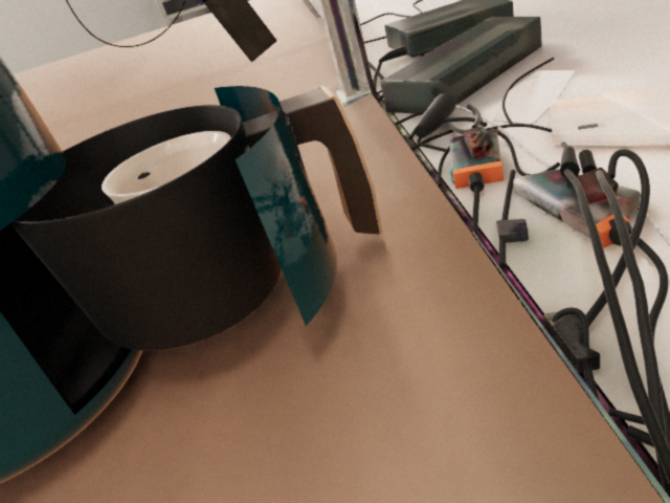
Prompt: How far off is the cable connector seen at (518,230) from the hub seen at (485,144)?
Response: Around 129 millimeters

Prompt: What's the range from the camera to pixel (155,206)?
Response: Around 306 millimeters

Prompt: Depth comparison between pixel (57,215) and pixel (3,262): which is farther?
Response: Pixel (3,262)

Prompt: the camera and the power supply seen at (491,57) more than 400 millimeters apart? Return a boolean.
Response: True

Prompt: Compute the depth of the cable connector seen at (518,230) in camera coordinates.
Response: Around 435 millimeters

